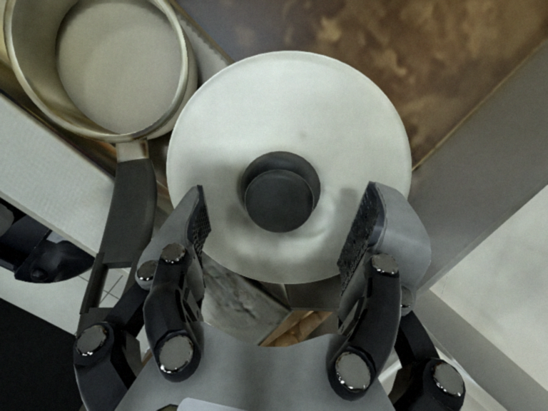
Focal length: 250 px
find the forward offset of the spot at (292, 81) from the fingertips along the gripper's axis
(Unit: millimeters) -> 33 millimeters.
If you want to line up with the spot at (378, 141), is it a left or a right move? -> Right.
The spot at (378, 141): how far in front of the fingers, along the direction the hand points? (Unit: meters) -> 0.024 meters.
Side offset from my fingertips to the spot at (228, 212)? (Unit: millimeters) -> Left 33 millimeters.
